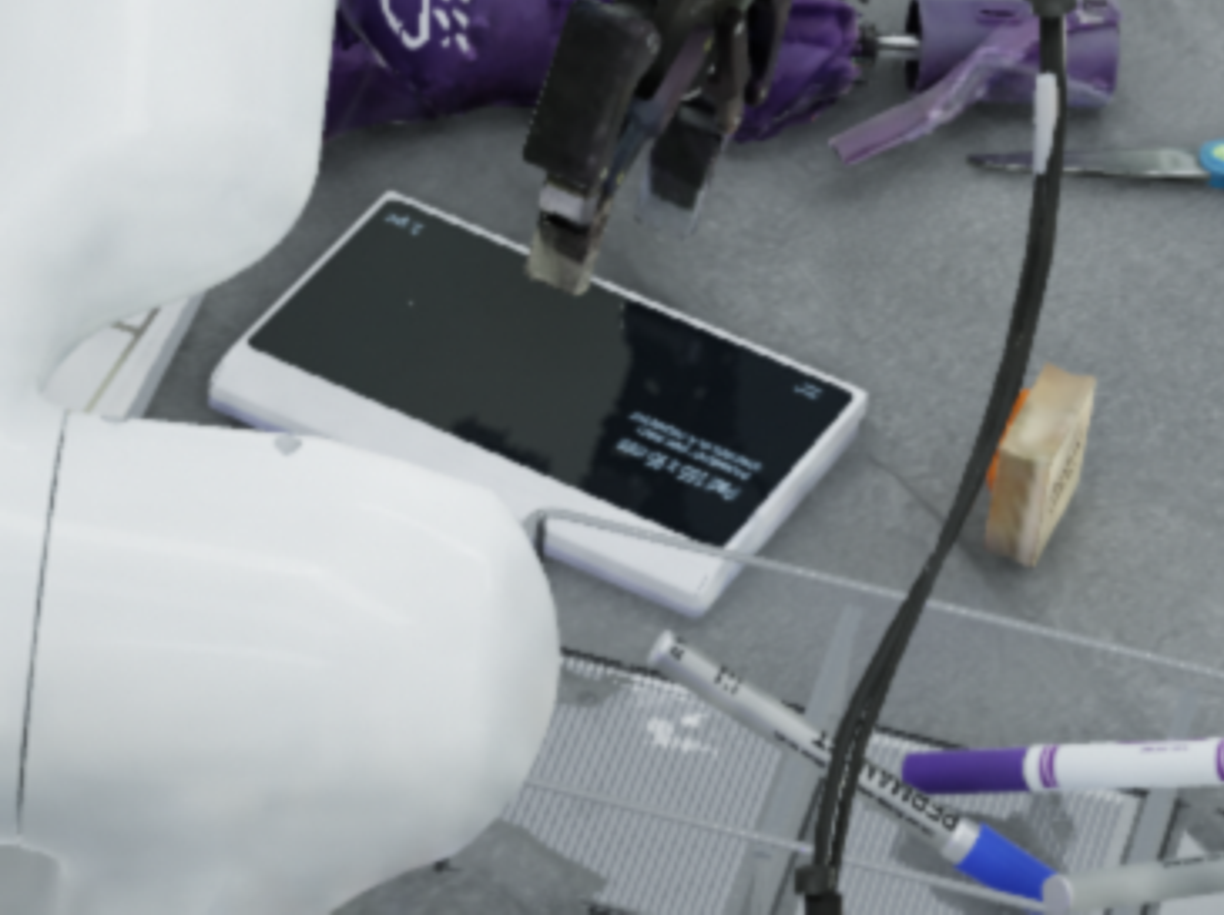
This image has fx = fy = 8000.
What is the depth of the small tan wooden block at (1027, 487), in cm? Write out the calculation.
Real span: about 6.6 cm
Edge pixels: (1001, 555), (1073, 376)
Span in the image = sqrt((1073 - 1001)^2 + (555 - 376)^2) = 193 px
Distance = focal length * real span / span in the image = 8000 * 6.6 / 193 = 273.6 cm
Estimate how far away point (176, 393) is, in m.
2.720
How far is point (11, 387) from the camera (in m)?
1.985
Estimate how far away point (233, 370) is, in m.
2.711
